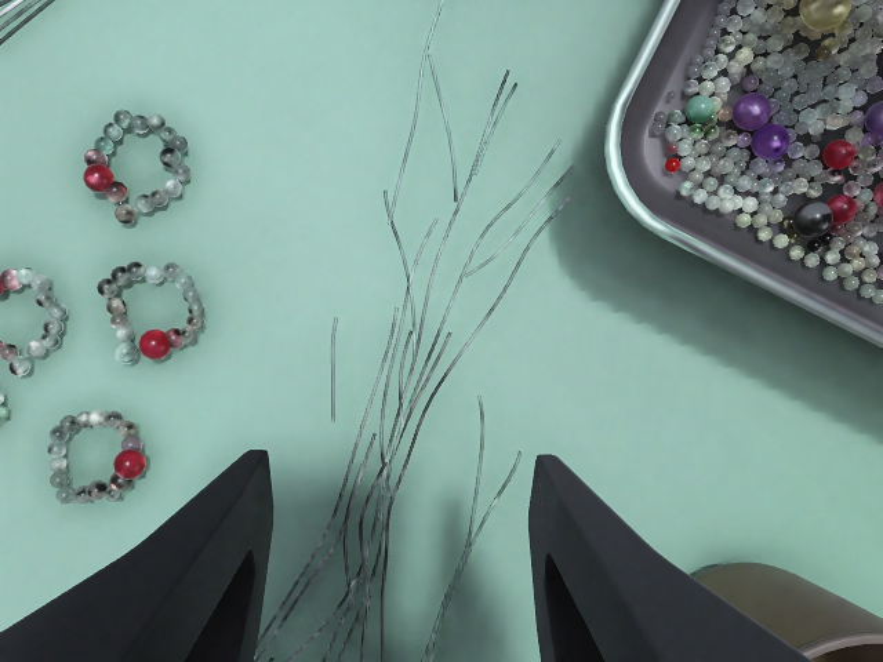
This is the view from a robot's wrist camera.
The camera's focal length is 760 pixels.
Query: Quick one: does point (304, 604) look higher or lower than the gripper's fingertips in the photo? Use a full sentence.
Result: In the photo, point (304, 604) appears lower than the gripper's fingertips.
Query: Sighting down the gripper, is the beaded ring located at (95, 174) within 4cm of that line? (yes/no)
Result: No.
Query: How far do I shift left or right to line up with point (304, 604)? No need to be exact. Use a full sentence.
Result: To be in line with point (304, 604), the fingertips should slide 3cm left.
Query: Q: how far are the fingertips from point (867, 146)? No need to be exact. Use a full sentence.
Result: From the fingertips, the distance to point (867, 146) comes to 17cm.
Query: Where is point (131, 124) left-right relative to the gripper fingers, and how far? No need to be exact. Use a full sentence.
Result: The off-center distance of point (131, 124) from the gripper centerline is 7cm left.
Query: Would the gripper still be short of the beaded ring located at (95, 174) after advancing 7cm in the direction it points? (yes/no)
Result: Yes.
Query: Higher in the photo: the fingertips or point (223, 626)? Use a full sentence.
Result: In the photo, the fingertips appear higher than point (223, 626).
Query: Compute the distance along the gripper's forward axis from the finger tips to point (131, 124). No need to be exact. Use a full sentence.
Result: For the fingertips to be even with point (131, 124), the arm must advance 11cm.
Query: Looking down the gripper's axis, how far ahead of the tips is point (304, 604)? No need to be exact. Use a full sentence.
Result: In the pointing direction, the distance still to close between the jaws and point (304, 604) is 5cm.
